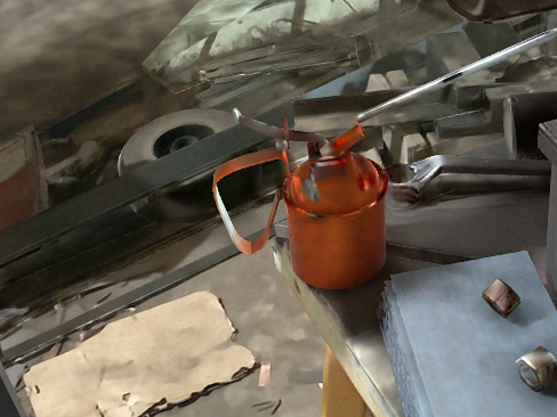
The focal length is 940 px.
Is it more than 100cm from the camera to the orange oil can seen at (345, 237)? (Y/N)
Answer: N
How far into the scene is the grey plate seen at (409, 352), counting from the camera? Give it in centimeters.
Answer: 57.8cm
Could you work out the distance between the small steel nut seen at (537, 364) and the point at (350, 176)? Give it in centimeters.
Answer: 17.5cm
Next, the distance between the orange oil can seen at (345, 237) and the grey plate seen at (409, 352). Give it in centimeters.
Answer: 9.6cm
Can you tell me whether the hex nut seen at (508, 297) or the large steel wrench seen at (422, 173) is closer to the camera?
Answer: The hex nut
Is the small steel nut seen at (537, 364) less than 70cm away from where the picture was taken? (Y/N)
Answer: Y
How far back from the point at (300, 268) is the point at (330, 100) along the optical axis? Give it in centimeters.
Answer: 107.6cm
